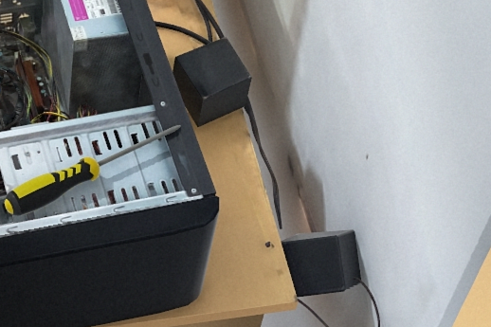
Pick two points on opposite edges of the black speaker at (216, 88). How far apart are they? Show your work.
Physical size: about 8.8 cm
Edge pixels: (198, 47), (228, 113)
Size in pixels = sqrt((228 - 198)^2 + (113 - 47)^2) = 72 px
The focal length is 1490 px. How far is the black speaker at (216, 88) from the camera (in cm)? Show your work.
Distance = focal length * physical size / size in pixels = 1490 * 8.8 / 72 = 182.1 cm
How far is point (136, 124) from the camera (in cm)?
159.5
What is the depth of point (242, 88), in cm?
178.4
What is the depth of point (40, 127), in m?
1.57
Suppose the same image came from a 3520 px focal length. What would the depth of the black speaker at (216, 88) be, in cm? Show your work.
Distance = focal length * physical size / size in pixels = 3520 * 8.8 / 72 = 430.2 cm
